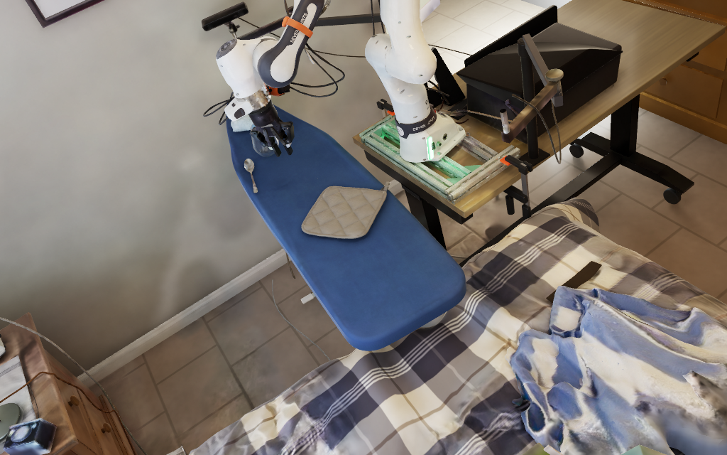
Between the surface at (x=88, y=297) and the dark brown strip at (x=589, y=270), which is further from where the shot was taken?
the surface at (x=88, y=297)
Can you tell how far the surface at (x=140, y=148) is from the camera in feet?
7.5 feet
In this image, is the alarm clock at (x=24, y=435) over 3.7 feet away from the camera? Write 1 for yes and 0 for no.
1
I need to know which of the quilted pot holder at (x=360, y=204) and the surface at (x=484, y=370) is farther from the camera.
the quilted pot holder at (x=360, y=204)
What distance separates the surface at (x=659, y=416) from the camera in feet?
3.9 feet
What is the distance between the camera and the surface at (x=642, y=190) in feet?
9.0 feet
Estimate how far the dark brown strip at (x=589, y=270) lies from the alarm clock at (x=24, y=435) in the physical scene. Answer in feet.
5.3 feet
